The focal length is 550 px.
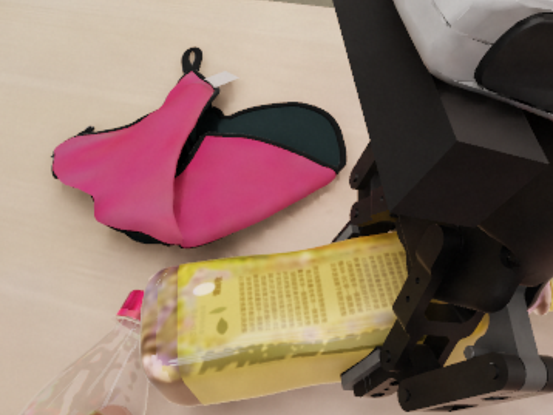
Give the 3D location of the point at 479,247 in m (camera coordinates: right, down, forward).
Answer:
(0.070, 0.014, 0.189)

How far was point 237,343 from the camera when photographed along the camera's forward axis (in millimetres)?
242

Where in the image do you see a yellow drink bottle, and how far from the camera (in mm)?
(198, 335), 246 mm

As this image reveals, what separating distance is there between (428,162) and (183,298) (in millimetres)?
169

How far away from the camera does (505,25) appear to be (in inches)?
4.03

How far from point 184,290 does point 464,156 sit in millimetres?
176

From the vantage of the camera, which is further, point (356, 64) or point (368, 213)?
point (368, 213)

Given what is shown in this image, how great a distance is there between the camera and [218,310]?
0.251 meters

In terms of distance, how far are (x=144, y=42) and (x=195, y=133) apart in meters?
0.139

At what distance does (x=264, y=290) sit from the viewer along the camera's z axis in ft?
0.835

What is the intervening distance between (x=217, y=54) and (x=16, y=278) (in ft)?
0.821

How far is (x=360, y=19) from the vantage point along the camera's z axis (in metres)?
0.153

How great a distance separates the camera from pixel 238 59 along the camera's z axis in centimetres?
49.1

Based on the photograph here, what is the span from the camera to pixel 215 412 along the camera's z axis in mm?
318

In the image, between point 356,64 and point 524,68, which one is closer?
point 524,68

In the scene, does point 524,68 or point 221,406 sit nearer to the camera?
point 524,68

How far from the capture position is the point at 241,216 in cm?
36.2

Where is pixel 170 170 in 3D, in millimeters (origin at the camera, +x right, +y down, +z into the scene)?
(-70, -25, 369)
